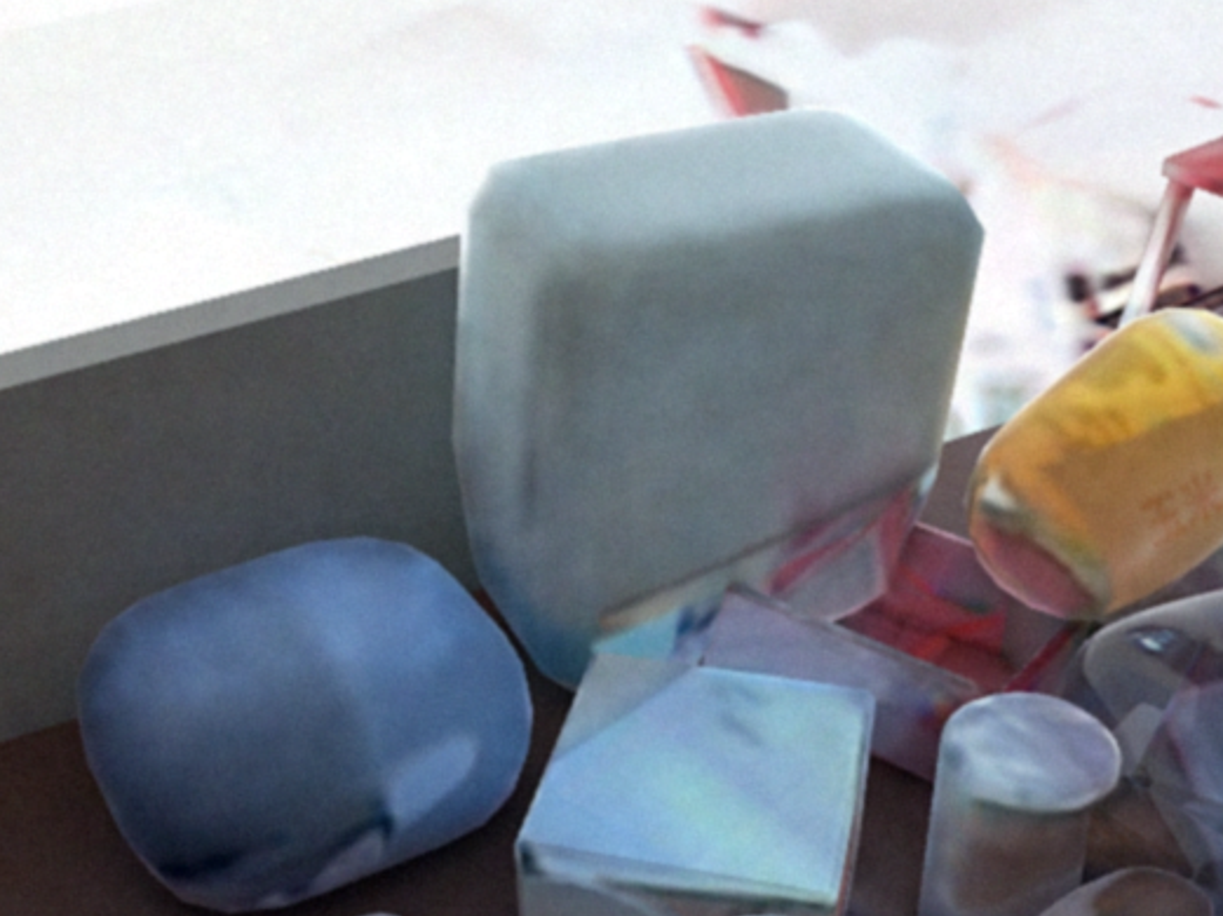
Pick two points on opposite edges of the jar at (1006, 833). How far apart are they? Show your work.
Real size ≈ 5.2 cm
Opposite edges: (932, 807), (1083, 860)
Size in the image = √((1083 − 932)² + (860 − 807)²) = 160 px
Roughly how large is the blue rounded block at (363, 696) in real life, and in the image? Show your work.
Real size ≈ 16.3 cm
Opposite edges: (103, 794), (509, 642)
Size in the image = √((509 − 103)² + (794 − 642)²) = 434 px
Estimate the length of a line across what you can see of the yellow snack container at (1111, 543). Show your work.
Real size ≈ 9.4 cm
Opposite edges: (1058, 377), (1208, 553)
Size in the image = √((1208 − 1058)² + (553 − 377)²) = 231 px
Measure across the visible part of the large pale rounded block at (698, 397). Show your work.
Real size ≈ 20.8 cm
Opposite edges: (453, 439), (959, 353)
Size in the image = √((959 − 453)² + (439 − 353)²) = 513 px
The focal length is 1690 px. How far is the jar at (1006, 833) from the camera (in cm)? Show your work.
Depth = focal length × real size ÷ size in the image = 1690 × 5.2 ÷ 160 = 54.9 cm
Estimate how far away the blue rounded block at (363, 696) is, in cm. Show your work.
Depth = focal length × real size ÷ size in the image = 1690 × 16.3 ÷ 434 = 63.5 cm
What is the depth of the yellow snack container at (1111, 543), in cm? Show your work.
Depth = focal length × real size ÷ size in the image = 1690 × 9.4 ÷ 231 = 68.8 cm
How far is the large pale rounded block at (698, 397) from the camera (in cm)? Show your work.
Depth = focal length × real size ÷ size in the image = 1690 × 20.8 ÷ 513 = 68.5 cm
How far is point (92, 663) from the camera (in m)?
0.659
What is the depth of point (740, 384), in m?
0.639
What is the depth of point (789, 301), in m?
0.624
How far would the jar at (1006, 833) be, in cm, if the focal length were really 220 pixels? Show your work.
Depth = focal length × real size ÷ size in the image = 220 × 5.2 ÷ 160 = 7.2 cm
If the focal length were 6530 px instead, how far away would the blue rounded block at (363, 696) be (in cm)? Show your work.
Depth = focal length × real size ÷ size in the image = 6530 × 16.3 ÷ 434 = 245.3 cm
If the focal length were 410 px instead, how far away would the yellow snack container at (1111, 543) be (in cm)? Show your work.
Depth = focal length × real size ÷ size in the image = 410 × 9.4 ÷ 231 = 16.7 cm
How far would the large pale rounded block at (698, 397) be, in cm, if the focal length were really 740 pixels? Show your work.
Depth = focal length × real size ÷ size in the image = 740 × 20.8 ÷ 513 = 30.0 cm
